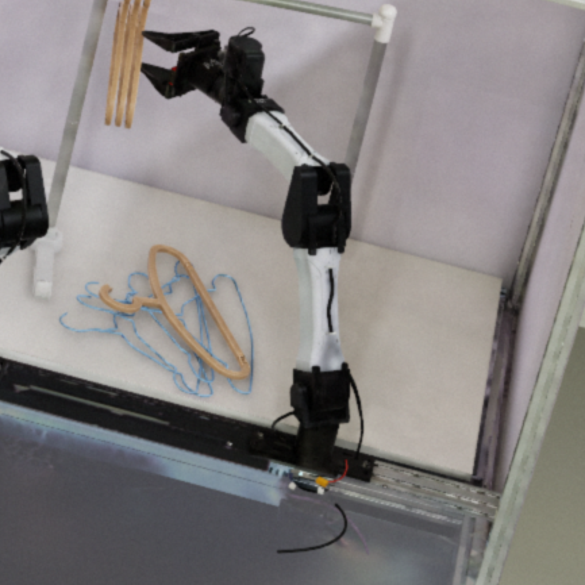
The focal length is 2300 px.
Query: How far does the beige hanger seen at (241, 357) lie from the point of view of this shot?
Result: about 12.7 ft
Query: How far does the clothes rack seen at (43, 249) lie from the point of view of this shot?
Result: about 13.3 ft
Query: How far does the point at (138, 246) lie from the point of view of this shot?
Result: about 13.7 ft
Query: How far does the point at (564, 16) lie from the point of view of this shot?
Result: about 13.5 ft
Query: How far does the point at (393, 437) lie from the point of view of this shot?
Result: about 12.4 ft
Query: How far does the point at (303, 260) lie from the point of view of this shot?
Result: about 11.8 ft
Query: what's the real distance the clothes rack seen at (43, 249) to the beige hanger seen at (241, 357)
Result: about 1.4 ft
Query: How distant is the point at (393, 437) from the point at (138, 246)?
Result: about 2.2 ft
